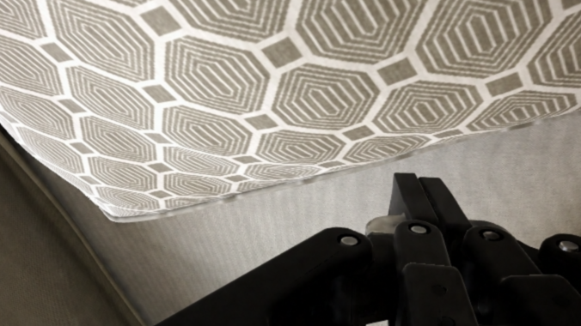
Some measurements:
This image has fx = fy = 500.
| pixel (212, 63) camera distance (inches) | 8 |
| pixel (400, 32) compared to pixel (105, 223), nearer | pixel (400, 32) |
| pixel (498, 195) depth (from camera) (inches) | 17 |
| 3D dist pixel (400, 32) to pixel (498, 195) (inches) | 11 |
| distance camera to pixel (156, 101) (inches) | 9 |
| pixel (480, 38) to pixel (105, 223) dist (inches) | 24 |
